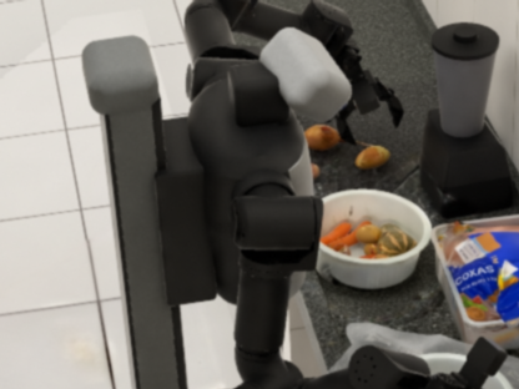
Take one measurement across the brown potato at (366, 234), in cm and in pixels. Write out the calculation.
True size ≈ 5.3 cm
Edges: (355, 234), (381, 234)
Size in the image = 381 − 355 = 26 px
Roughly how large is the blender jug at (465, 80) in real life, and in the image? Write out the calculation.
True size ≈ 23.7 cm
Edges: (465, 22), (465, 136)
Size in the image = 136 − 22 = 114 px
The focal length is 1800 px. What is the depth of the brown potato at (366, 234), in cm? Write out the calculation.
Distance = focal length × true size / size in the image = 1800 × 5.3 / 26 = 366.9 cm
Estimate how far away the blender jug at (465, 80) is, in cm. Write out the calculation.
Distance = focal length × true size / size in the image = 1800 × 23.7 / 114 = 374.2 cm
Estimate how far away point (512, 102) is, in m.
3.797
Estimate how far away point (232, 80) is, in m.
3.003
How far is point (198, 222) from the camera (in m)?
3.057
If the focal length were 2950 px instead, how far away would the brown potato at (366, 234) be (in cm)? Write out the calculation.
Distance = focal length × true size / size in the image = 2950 × 5.3 / 26 = 601.3 cm
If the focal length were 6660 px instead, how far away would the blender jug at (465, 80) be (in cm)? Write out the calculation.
Distance = focal length × true size / size in the image = 6660 × 23.7 / 114 = 1384.6 cm
